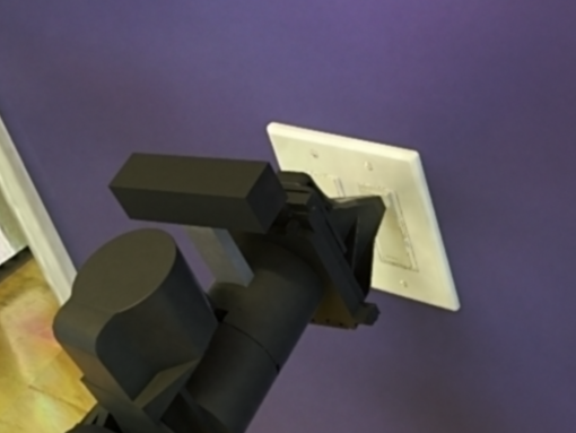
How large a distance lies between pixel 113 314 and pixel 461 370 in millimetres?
350

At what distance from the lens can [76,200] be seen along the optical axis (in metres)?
1.110

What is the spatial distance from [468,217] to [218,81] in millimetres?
203

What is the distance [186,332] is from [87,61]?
15.80 inches

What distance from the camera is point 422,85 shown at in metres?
0.721

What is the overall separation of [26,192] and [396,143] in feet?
1.586

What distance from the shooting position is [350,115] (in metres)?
0.782

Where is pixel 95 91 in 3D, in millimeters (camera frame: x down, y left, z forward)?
(-96, 147, 973)

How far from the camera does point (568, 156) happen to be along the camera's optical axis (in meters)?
0.676

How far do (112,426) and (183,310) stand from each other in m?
0.098

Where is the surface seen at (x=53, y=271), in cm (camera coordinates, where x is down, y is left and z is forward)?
(5.3, 22.2, 120.6)

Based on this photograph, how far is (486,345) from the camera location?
32.71 inches

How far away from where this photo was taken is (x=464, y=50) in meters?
0.682

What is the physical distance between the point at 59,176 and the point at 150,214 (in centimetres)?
46.5

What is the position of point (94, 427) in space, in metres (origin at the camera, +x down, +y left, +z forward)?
(0.108, 0.099, 0.650)

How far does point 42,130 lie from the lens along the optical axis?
3.518 feet

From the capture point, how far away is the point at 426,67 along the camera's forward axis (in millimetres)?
710

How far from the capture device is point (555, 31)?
0.631 metres
